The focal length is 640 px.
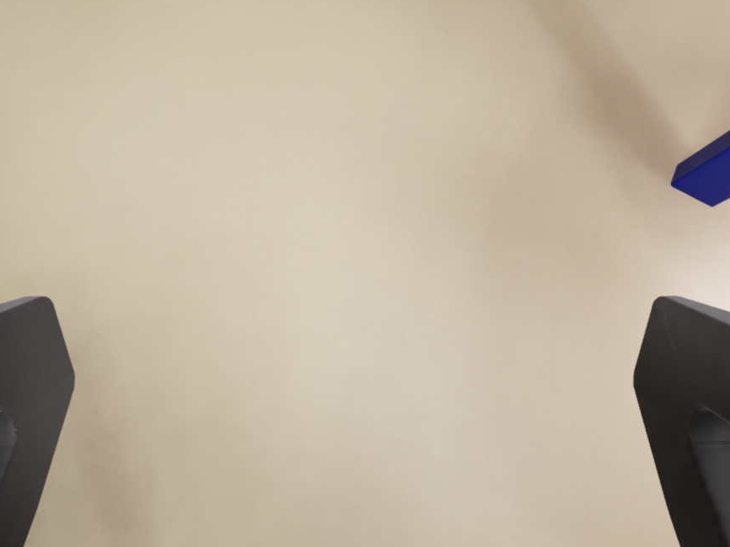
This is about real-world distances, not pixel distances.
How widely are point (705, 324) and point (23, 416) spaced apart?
0.076m

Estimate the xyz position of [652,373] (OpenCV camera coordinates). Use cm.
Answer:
(3.6, 1.3, 8.1)

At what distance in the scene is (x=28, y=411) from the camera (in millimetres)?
75

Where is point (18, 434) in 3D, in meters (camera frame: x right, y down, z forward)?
(-0.039, 0.018, 0.073)

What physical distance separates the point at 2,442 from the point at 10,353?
0.40 inches

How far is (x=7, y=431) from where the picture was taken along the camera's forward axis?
0.236ft

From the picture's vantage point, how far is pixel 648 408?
0.268 feet

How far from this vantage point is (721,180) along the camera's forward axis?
614 mm

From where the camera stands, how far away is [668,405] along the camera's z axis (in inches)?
3.01

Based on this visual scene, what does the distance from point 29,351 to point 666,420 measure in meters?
0.076

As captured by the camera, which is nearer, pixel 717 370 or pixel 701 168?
pixel 717 370

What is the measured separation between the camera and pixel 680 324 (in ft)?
0.241

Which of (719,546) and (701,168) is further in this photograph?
(701,168)

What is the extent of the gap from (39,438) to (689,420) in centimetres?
7.6

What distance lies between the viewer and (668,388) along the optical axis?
0.251ft

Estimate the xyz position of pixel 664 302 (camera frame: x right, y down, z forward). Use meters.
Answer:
(0.036, 0.003, 0.078)

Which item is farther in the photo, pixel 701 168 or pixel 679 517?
pixel 701 168

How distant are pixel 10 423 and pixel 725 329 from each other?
7.7cm

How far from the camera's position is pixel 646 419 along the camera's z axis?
82mm

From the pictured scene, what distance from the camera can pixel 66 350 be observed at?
3.32 inches
